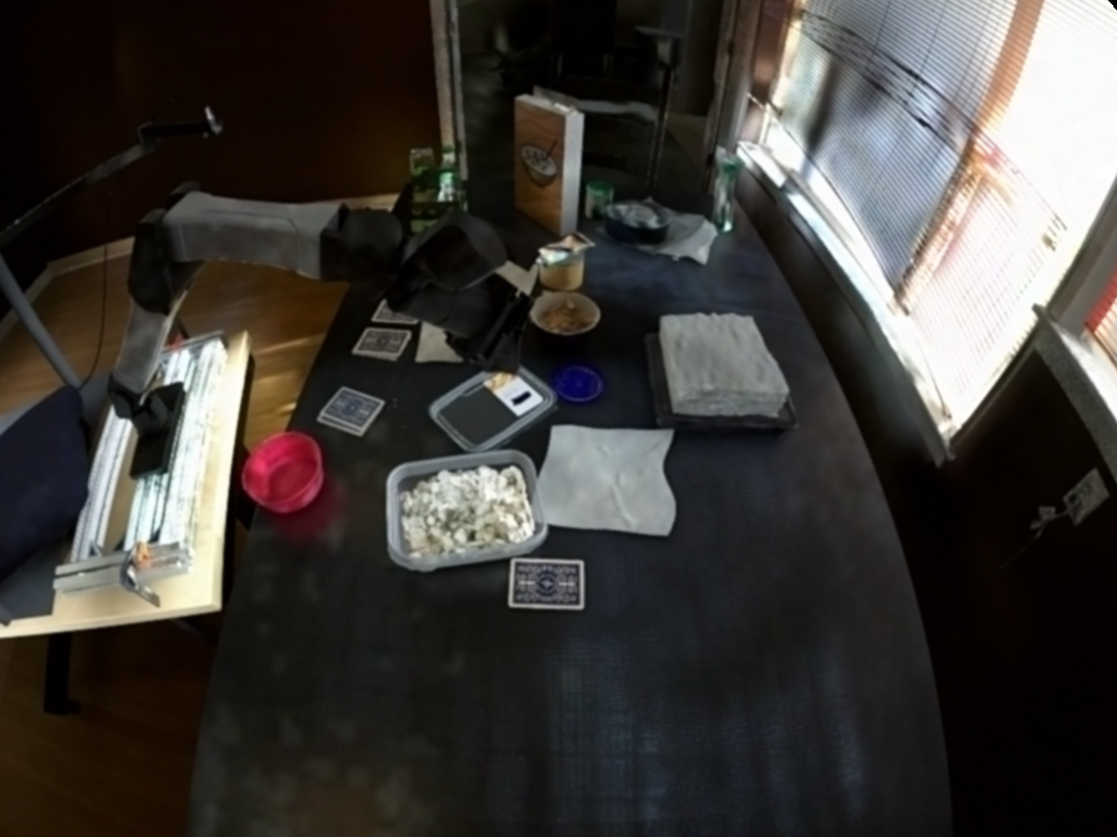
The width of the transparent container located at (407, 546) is 181 mm.
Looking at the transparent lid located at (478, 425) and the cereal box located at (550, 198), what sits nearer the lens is the transparent lid.
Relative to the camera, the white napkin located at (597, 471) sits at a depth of 693 mm.
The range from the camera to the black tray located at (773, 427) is 706 mm.
